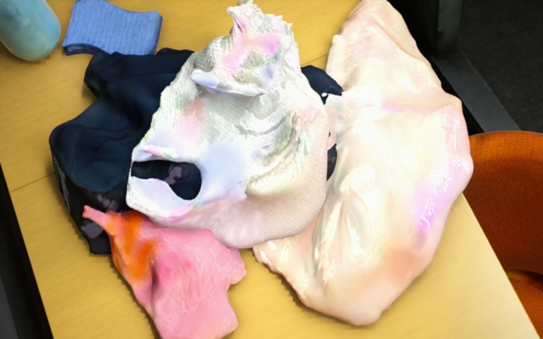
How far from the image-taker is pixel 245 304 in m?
0.918

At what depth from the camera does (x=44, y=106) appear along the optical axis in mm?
1037

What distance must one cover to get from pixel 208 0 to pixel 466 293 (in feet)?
1.504

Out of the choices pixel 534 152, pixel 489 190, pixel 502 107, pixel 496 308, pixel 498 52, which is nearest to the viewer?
pixel 496 308

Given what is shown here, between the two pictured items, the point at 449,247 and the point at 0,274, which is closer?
the point at 449,247

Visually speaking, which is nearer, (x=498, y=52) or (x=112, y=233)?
(x=112, y=233)

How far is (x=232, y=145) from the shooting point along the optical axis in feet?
2.927

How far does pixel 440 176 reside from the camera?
0.897 m

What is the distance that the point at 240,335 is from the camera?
0.907m

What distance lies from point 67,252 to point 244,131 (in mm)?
247

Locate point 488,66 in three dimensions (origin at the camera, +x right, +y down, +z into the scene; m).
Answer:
(0.441, -0.209, 1.789)

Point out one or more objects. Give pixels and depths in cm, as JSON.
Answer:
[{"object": "crumpled whitish cloth", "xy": [263, 135], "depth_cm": 89.6}, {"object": "cream pale pink cloth", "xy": [403, 205], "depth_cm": 88.1}]

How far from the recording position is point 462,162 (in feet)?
2.969

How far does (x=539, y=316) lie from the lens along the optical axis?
1166 mm

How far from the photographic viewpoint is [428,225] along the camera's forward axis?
883 mm

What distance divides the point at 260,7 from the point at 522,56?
90.7cm

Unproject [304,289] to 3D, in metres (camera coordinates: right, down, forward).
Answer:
(0.033, 0.122, 0.889)

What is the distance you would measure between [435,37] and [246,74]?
2.843 ft
